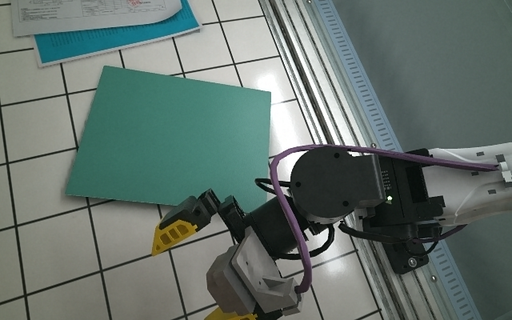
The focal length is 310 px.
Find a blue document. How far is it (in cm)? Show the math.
Location: (64, 48)
Opposite edges: (34, 51), (196, 14)
Apparent size = √((196 - 34)² + (51 - 14)²) = 166 px
Actual size ≈ 29.7 cm
Depth = focal length × actual size / apparent size = 310 × 29.7 / 166 = 55.5 cm
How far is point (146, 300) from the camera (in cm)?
46.1
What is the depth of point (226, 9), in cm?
64.4
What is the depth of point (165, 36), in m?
0.594
